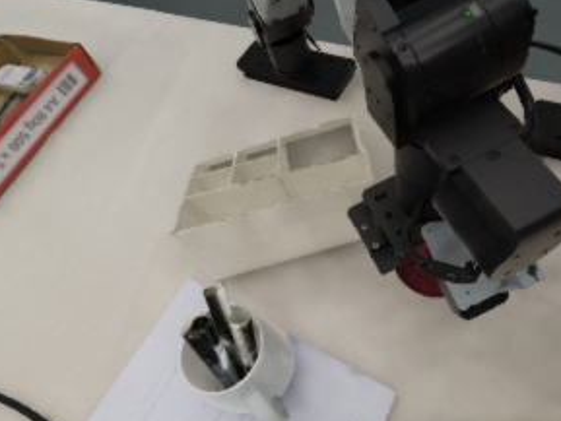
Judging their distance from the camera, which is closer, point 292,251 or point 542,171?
point 542,171

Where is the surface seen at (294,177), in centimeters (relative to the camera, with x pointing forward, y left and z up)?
(50.7, -2.1, 4.0)

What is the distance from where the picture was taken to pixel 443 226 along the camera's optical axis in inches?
12.89

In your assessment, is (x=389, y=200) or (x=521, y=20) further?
(x=389, y=200)

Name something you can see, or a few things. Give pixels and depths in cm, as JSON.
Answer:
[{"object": "cream divided tray", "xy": [243, 218], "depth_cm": 46.0}]

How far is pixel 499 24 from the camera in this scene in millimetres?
192

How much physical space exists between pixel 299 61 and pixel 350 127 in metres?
0.133

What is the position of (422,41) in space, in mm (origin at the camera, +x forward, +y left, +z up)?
(193, -67, 79)

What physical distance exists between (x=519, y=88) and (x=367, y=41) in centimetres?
9.8

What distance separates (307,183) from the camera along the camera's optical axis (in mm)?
525

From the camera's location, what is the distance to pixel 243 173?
0.589m

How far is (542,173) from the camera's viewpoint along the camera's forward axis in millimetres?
207

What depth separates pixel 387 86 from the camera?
205 millimetres

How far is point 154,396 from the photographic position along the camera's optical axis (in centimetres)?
51.5

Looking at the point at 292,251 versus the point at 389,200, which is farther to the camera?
the point at 292,251

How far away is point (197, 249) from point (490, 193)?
35.3 cm

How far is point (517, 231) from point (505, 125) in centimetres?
6.4

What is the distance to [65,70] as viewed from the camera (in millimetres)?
809
